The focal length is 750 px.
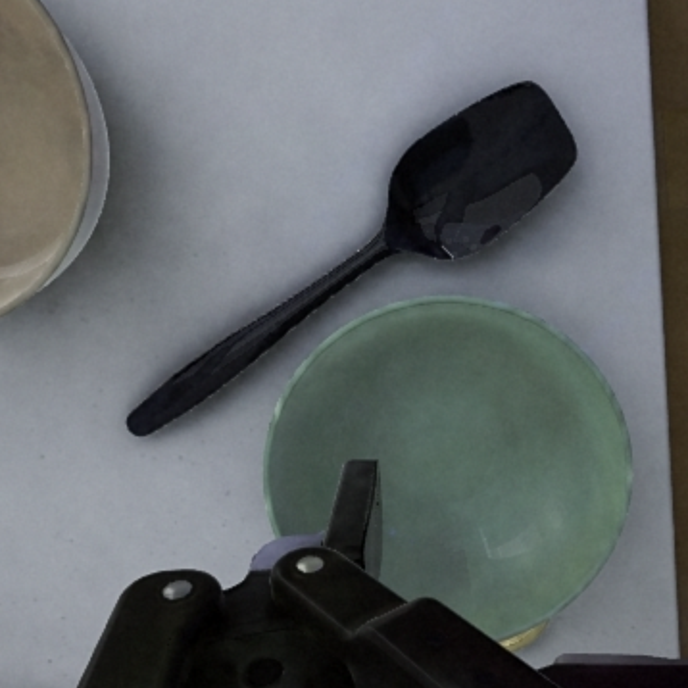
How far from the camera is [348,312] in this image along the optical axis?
1.201 feet

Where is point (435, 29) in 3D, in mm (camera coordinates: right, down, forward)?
(42, -137, 345)

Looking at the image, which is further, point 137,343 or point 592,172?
point 137,343

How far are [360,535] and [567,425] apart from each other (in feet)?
0.771

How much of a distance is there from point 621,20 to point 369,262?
153mm

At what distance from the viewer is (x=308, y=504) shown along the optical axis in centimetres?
33.5

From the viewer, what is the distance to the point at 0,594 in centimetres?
40.8

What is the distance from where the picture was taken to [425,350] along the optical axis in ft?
1.158

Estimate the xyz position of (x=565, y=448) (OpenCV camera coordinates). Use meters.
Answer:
(0.104, 0.049, 0.339)

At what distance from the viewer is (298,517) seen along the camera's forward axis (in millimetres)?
323

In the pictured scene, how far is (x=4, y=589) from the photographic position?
407mm

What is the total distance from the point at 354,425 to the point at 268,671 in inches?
10.06

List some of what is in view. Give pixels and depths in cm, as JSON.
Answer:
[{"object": "black utensil", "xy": [477, 160], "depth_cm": 33.6}]

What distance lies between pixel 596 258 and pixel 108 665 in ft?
1.008

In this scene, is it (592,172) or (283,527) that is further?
(592,172)

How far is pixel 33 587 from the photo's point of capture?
405mm

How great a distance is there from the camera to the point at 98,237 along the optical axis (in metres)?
0.375
